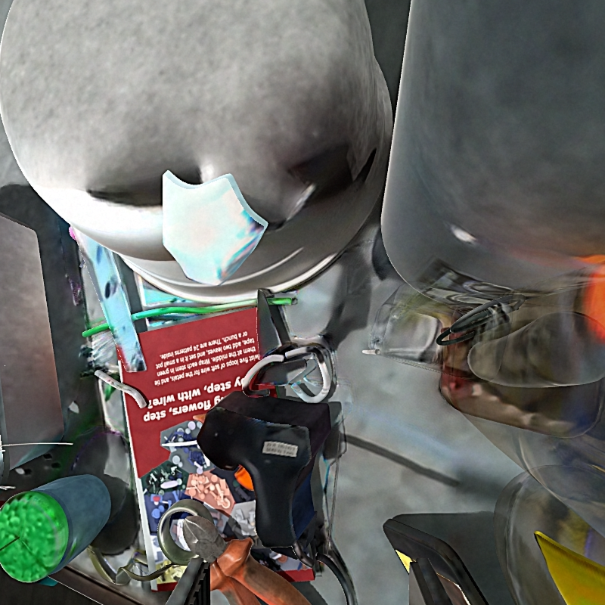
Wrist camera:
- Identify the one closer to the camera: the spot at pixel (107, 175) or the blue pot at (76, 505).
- the spot at pixel (107, 175)
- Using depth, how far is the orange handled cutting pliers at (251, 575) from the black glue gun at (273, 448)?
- around 4.2 inches
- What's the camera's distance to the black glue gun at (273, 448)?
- around 9.0 inches
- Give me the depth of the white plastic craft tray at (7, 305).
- around 11.8 inches
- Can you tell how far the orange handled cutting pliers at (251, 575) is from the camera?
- around 8.9 inches
